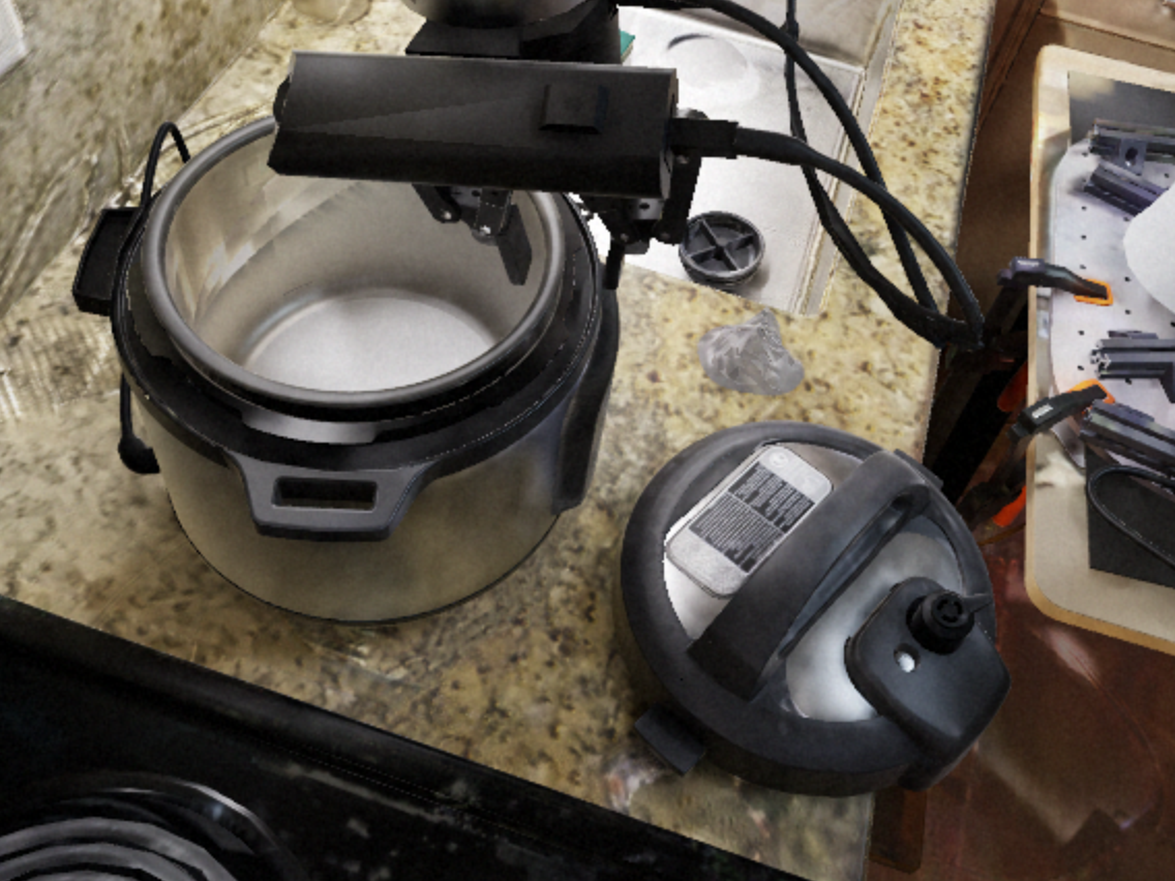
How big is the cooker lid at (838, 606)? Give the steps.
True size ~ 20.8 cm
Endpoints: (614, 624), (992, 594)
Size in the image = sqrt((992 - 614)**2 + (624 - 594)**2) = 379 px
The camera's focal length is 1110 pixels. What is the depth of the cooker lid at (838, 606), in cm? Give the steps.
Distance from the camera = focal length * true size / size in the image = 1110 * 20.8 / 379 = 60.9 cm
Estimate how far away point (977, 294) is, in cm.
174.8
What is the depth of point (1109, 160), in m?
1.093
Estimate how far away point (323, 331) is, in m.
0.660
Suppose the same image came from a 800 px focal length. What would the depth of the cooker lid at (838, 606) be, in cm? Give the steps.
Distance from the camera = focal length * true size / size in the image = 800 * 20.8 / 379 = 43.9 cm
